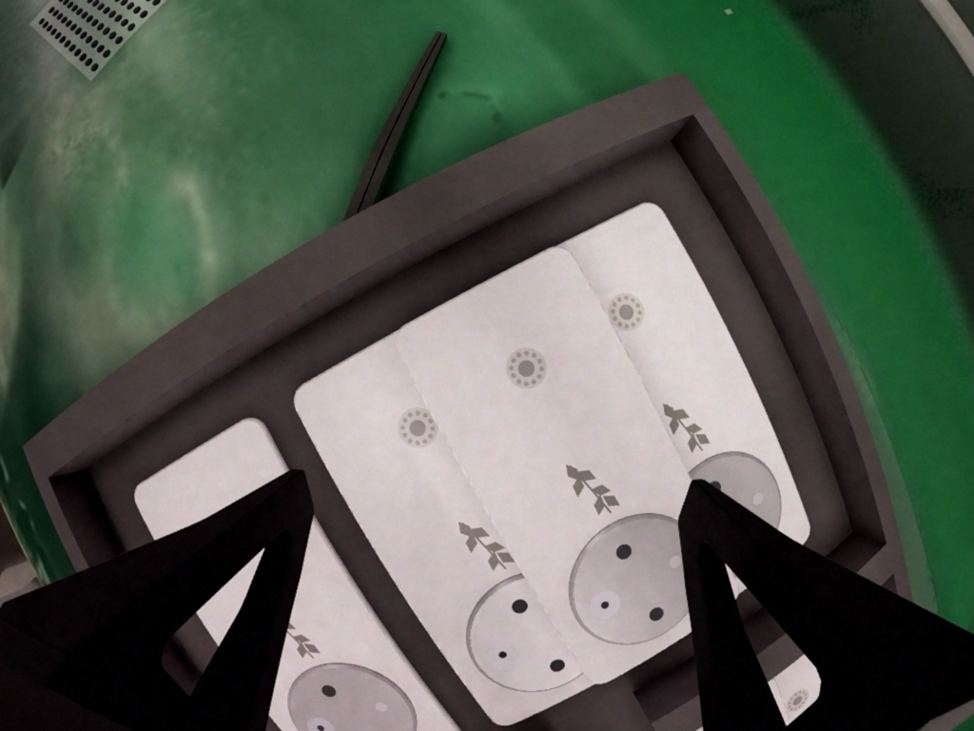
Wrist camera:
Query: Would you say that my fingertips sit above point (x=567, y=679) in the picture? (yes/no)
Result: yes
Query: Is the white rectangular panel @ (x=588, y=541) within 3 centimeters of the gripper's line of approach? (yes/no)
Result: no
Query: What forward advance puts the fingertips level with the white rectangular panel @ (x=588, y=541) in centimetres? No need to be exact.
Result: 4
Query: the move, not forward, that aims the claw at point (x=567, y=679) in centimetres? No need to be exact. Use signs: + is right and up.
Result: [3, -11]
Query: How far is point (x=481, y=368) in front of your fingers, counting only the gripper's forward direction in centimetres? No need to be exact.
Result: 7
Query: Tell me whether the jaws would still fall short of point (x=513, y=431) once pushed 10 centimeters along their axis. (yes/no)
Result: no
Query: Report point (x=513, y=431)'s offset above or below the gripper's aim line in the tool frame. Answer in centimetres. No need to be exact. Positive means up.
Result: -2
